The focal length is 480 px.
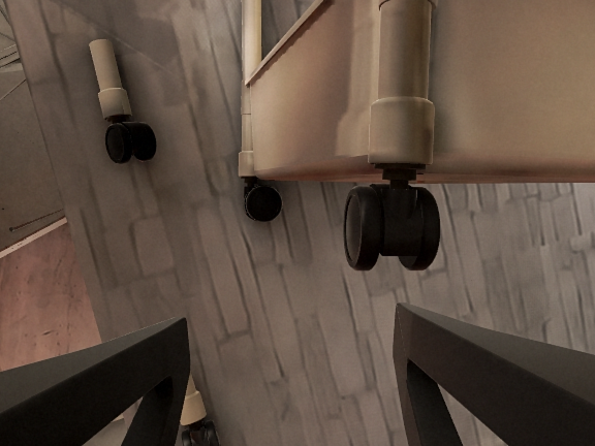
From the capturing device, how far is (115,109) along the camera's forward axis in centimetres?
35.3

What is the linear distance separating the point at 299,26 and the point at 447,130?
0.11 metres

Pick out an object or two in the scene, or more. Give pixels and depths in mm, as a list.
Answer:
- caster (389, 220): 150 mm

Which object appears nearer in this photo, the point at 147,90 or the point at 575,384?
the point at 575,384

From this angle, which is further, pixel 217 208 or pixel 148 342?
pixel 217 208

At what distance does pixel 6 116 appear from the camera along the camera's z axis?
1.835ft

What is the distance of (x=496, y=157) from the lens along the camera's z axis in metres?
0.17

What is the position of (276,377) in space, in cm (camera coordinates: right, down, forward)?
(-1.8, 13.4, 41.6)

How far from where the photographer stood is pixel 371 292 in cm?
43.8

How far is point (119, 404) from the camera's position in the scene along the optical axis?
0.242 feet

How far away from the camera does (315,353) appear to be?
425 millimetres

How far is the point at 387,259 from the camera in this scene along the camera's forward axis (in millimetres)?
441

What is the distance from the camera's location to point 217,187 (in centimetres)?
39.7

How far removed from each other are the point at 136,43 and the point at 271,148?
0.491 feet

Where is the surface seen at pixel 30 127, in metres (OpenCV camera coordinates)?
(-0.312, -0.112, 0.567)

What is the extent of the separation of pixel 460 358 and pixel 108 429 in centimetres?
81.6

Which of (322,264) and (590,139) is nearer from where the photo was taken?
(590,139)

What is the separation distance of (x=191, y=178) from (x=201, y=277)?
0.08 meters
